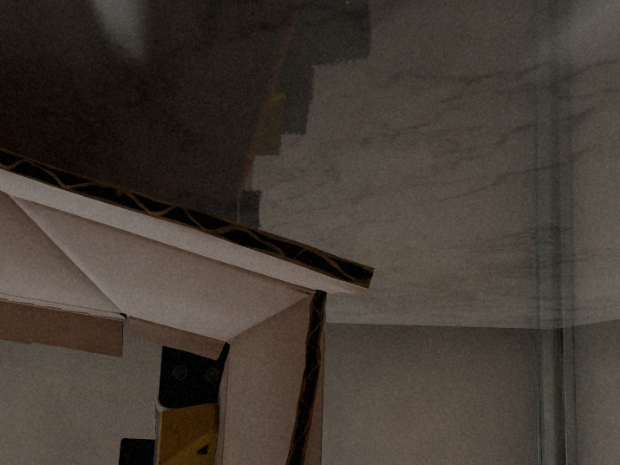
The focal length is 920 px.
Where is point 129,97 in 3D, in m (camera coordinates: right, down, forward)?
(-0.030, -0.023, 0.153)

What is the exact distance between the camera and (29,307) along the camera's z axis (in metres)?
0.45

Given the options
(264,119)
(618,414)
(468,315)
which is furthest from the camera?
(618,414)

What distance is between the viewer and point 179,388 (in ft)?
1.68

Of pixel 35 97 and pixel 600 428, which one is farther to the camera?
pixel 600 428

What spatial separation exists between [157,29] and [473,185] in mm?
113

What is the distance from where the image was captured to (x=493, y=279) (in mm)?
425

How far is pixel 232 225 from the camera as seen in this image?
0.08m

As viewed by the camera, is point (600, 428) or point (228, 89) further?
point (600, 428)

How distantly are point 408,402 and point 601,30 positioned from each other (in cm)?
79.1

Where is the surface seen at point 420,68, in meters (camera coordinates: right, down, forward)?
(0.016, -0.024, 0.136)

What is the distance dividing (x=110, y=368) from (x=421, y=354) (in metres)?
0.30

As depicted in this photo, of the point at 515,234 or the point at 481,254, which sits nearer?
the point at 515,234

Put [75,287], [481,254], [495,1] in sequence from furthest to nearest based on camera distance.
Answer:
[481,254], [75,287], [495,1]

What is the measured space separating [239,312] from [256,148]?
45mm

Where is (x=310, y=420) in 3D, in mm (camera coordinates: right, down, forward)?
(0, 21, 102)

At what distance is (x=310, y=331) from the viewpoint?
0.12 meters

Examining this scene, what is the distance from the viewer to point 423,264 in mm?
373

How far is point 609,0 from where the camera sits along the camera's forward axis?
110 millimetres

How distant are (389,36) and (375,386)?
30.89 inches

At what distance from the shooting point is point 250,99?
153 mm

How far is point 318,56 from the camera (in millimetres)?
132

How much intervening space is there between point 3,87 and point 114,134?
3.1 centimetres
